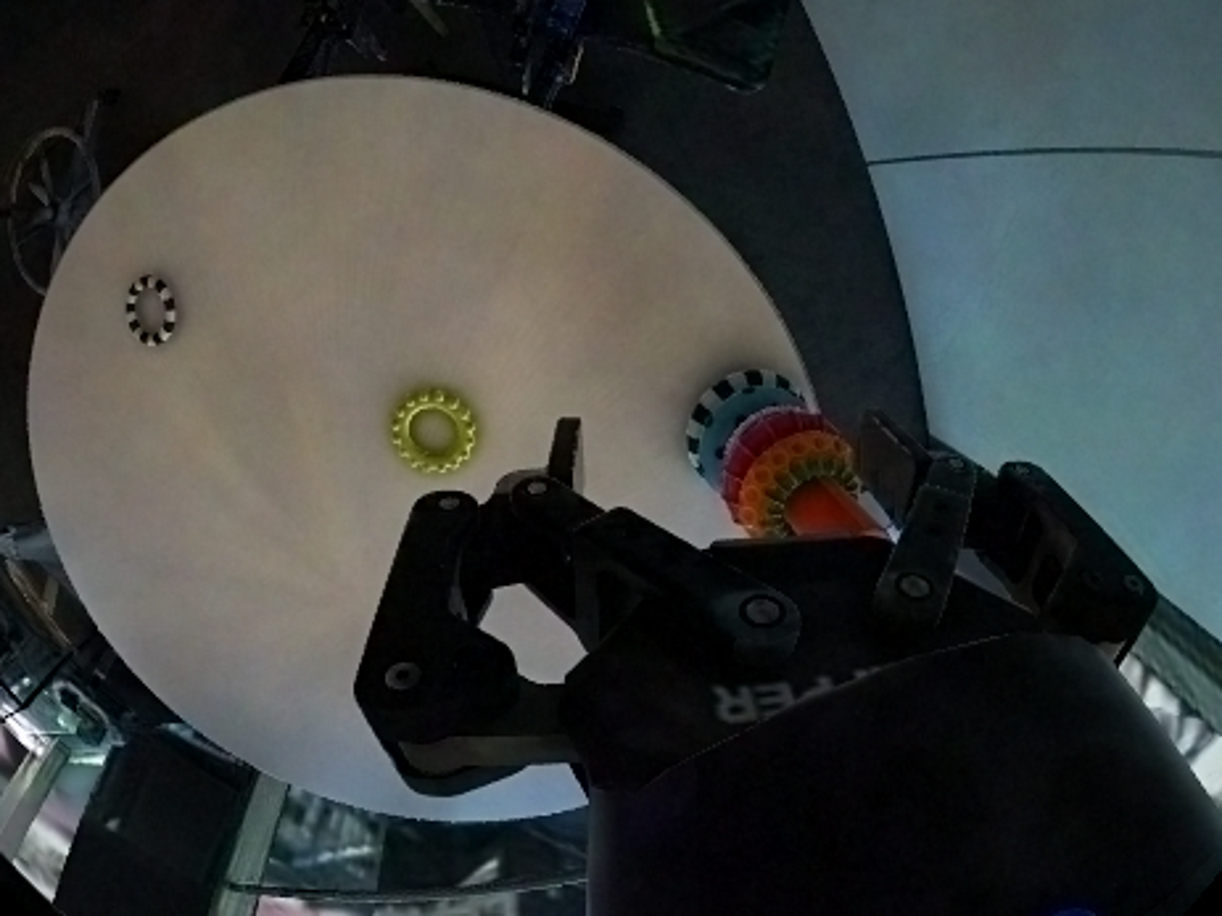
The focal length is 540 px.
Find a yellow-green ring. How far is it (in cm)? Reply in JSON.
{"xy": [399, 423], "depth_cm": 39.4}
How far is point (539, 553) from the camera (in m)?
0.113
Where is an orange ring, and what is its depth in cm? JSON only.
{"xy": [766, 476], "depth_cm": 31.4}
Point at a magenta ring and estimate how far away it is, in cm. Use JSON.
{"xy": [742, 455], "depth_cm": 33.7}
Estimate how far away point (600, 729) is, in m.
0.060
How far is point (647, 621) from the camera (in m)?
0.079
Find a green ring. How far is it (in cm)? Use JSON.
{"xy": [787, 484], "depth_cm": 30.7}
